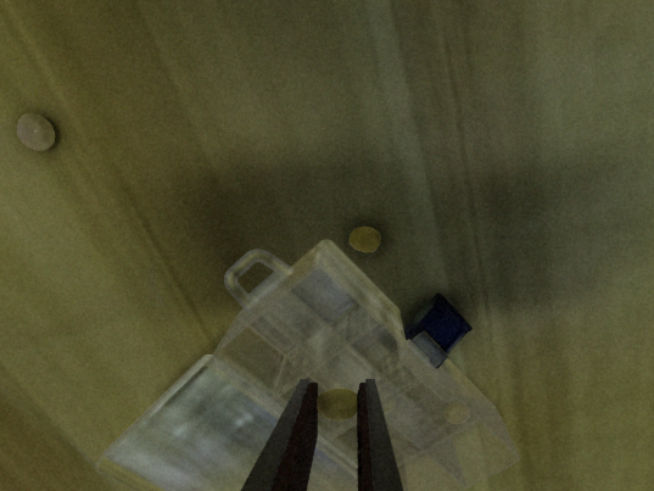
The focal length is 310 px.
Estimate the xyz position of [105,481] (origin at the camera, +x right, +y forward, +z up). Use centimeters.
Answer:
(-13.9, 21.4, -15.1)

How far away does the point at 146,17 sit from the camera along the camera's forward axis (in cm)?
11.3

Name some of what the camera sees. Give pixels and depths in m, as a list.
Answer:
- yellow gemstone (336, 399): 0.104 m
- small pale gemstone (42, 133): 0.127 m

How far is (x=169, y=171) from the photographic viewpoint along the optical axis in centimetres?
13.3

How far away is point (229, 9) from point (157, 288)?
0.120 metres

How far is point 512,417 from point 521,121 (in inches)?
6.21

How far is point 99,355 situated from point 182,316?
54 mm

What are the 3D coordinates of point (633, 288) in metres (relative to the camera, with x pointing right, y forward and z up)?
(0.144, 0.130, -0.020)

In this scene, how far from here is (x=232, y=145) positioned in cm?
12.6

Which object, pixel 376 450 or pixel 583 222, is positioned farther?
pixel 583 222

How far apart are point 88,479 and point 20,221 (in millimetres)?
174

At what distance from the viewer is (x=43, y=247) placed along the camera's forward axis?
6.00 inches

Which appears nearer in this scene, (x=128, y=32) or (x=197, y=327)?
(x=128, y=32)

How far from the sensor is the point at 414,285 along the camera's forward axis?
0.141 meters

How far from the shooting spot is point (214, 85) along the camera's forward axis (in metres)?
0.119

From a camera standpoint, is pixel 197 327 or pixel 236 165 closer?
pixel 236 165

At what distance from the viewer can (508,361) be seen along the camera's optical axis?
152 mm

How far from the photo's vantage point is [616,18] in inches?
3.78
